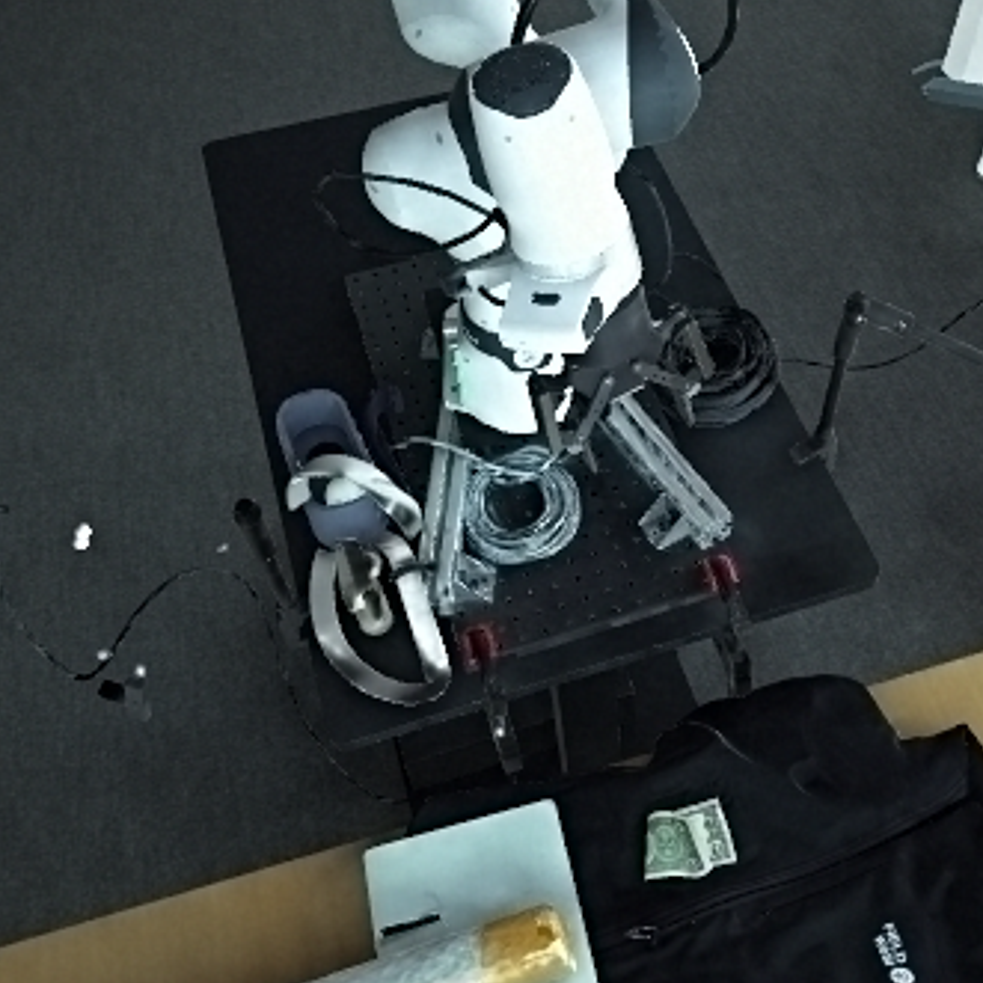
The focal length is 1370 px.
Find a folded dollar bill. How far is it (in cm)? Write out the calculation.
Pixel: (687, 830)
Endpoints: (647, 850), (730, 832)
Size in pixels = sqrt((730 - 647)^2 + (850 - 832)^2) = 85 px
Actual size: about 8.6 cm
Depth = focal length * actual size / size in pixels = 1370 * 8.6 / 85 = 138.6 cm
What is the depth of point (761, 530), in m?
1.511
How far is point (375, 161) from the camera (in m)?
1.234
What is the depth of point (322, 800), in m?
2.188
